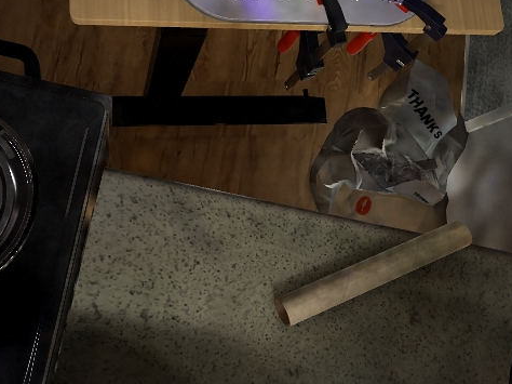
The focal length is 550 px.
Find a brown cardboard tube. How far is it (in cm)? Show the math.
Pixel: (299, 299)
Edges: (277, 314), (469, 230)
Apparent span = sqrt((469 - 277)^2 + (314 - 230)^2) = 210 px
Physical span: about 27.8 cm
Distance = focal length * physical span / apparent span = 550 * 27.8 / 210 = 72.8 cm
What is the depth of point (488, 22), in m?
0.896
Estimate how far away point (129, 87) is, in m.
1.618
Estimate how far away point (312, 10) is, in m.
0.824
